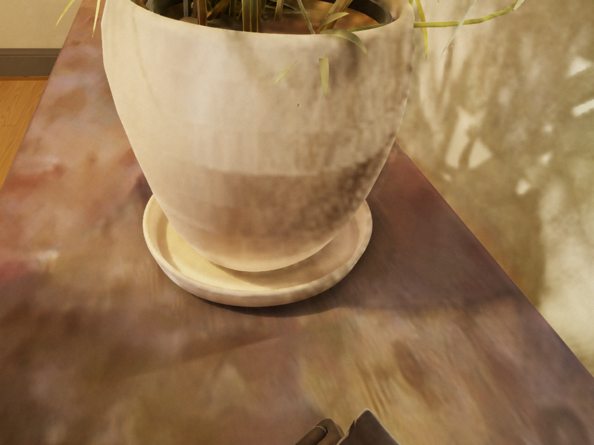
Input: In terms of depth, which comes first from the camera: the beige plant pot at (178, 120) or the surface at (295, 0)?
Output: The beige plant pot at (178, 120).
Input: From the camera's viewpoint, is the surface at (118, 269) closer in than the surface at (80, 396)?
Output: No.
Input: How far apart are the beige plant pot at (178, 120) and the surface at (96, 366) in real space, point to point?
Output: 13.7 cm.
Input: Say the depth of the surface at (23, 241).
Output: 33.3 cm.
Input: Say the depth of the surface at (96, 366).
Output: 25.8 cm.
